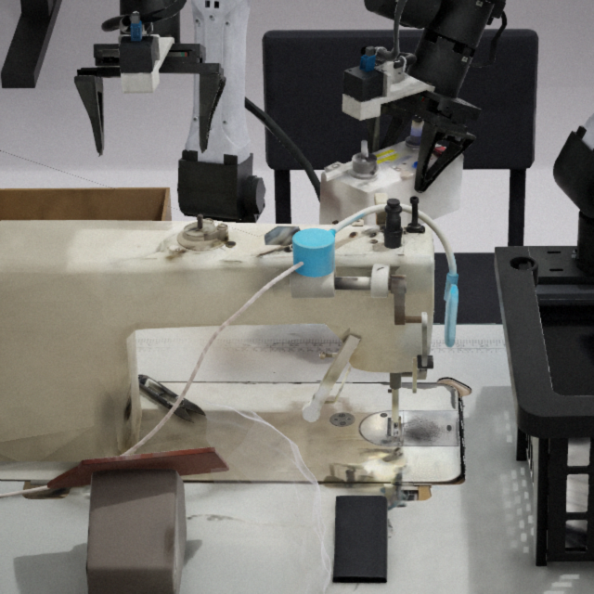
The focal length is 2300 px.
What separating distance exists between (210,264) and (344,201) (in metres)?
0.222

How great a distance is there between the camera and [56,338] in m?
2.193

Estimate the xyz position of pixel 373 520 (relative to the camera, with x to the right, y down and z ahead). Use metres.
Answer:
(0.072, 0.209, 2.152)

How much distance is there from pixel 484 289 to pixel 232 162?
0.741m

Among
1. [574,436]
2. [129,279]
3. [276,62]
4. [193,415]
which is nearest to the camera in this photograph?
[574,436]

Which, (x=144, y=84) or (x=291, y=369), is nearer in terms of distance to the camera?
(x=144, y=84)

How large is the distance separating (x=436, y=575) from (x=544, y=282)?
0.528 m

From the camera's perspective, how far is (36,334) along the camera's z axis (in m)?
2.192

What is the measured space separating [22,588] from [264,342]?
1.546 feet

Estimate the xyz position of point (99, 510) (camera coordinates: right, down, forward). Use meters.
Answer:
(-0.175, 0.189, 2.036)

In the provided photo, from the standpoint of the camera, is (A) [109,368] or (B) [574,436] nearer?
(B) [574,436]

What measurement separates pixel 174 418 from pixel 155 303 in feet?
0.619

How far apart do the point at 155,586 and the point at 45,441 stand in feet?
0.927

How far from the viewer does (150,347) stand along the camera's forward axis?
2440mm

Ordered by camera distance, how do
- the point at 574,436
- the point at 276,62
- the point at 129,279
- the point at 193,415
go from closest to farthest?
1. the point at 574,436
2. the point at 129,279
3. the point at 193,415
4. the point at 276,62

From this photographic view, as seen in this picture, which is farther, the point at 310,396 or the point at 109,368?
the point at 310,396

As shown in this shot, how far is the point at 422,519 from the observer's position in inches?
85.23

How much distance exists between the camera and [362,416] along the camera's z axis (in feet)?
7.602

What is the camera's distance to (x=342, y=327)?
2188 millimetres

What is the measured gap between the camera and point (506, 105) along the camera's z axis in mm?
3018

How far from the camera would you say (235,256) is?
2.166m

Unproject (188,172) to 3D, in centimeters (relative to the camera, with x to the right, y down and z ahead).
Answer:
(-11.6, -13.4, 246.0)

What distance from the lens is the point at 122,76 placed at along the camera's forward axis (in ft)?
6.802
